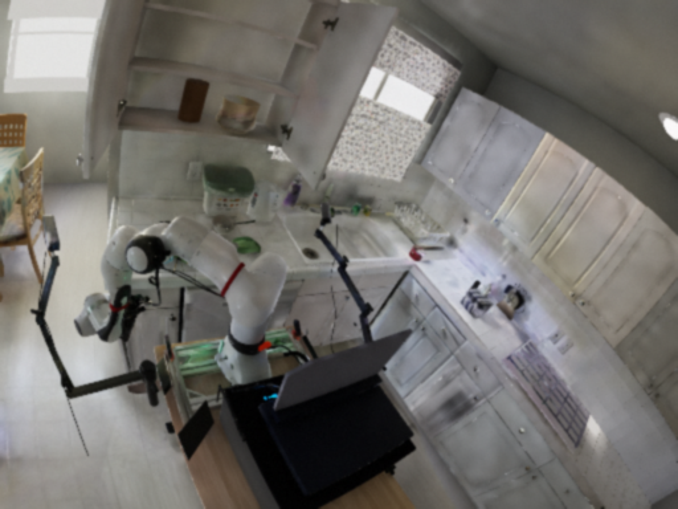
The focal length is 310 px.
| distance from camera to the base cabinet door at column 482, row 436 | 1.56 m. |
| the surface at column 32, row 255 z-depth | 1.41 m. |
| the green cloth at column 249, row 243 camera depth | 1.48 m. |
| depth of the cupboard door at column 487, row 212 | 1.86 m. |
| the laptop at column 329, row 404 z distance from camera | 0.76 m. |
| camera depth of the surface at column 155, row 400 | 0.74 m. |
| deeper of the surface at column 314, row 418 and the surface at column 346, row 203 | The surface at column 346, row 203. |
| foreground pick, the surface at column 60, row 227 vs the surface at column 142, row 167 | The surface at column 142, row 167. |
